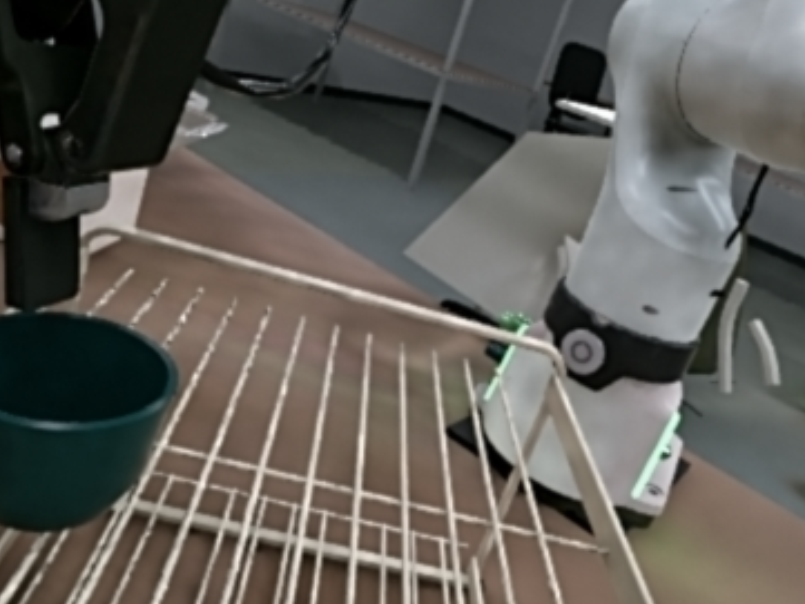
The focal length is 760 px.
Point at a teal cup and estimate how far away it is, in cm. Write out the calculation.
Position in the image: (27, 397)
Opposite edges: (55, 312), (55, 532)
Size in the image = 532 - 312 = 220 px
Actual size ~ 7.0 cm
Distance from the camera = focal length * actual size / size in the image = 760 * 7.0 / 220 = 24.2 cm
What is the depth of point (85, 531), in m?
0.429
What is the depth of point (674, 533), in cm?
62.0
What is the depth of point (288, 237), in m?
0.975
